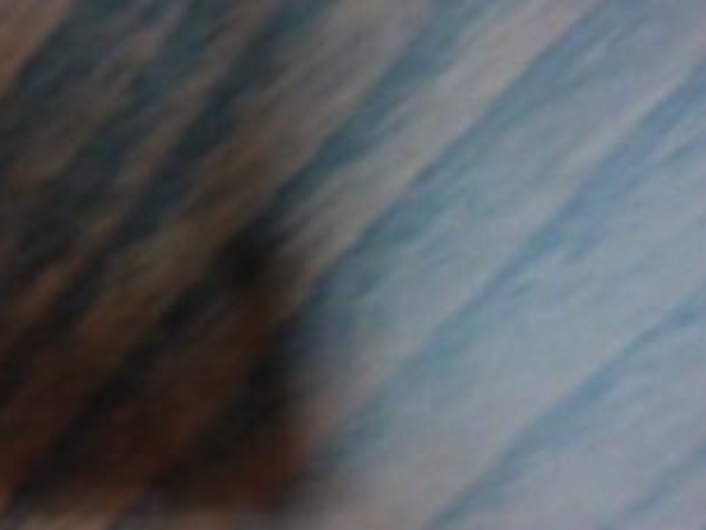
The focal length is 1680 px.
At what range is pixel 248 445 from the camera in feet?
0.418

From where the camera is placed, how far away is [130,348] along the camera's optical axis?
122mm

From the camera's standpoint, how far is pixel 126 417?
0.413 ft

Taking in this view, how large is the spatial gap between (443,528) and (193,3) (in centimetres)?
4.8

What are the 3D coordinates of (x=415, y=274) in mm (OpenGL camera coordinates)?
(4, -1, -119)

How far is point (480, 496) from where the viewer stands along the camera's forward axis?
0.427 feet

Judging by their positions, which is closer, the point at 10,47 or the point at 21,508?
the point at 10,47

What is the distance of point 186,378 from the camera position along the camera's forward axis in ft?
0.406

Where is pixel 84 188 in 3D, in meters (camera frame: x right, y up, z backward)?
(-0.018, 0.005, -0.115)

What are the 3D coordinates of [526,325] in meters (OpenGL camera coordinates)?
(0.012, -0.004, -0.121)

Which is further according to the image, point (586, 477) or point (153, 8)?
point (586, 477)

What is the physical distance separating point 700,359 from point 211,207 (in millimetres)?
37

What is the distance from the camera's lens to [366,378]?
124mm

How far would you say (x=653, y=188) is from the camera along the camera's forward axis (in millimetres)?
115

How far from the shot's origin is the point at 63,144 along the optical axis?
0.370 ft

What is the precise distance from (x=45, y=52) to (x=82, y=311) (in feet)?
0.068

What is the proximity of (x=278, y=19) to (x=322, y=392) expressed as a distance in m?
0.030

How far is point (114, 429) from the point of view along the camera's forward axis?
127 millimetres
